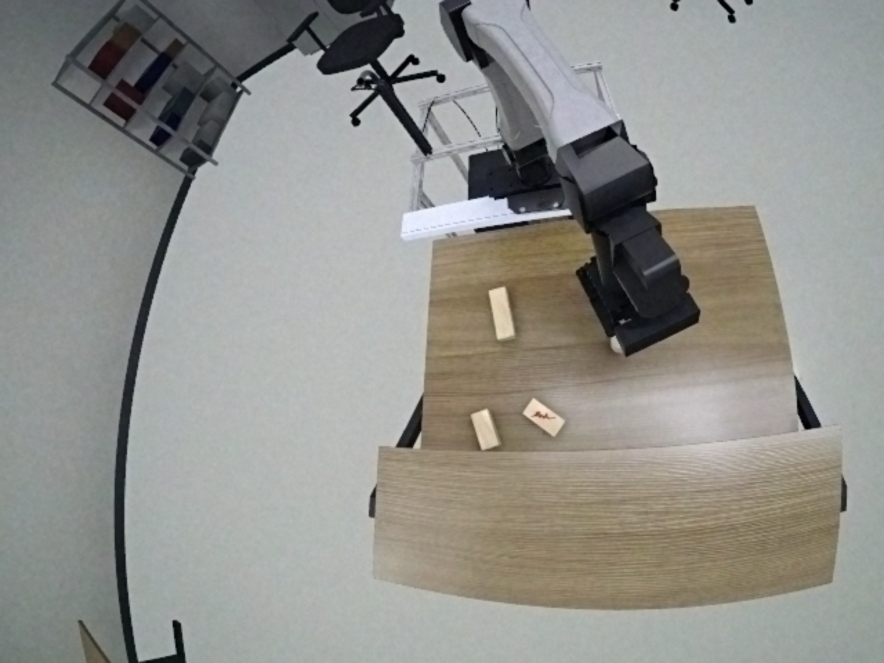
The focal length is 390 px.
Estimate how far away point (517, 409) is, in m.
0.61
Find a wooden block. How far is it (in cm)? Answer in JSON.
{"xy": [551, 423], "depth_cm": 56.7}
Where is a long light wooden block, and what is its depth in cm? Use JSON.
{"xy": [502, 303], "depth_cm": 65.7}
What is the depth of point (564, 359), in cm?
60.2
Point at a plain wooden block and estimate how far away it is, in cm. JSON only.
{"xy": [486, 430], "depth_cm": 60.6}
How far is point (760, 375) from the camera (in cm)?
46.1
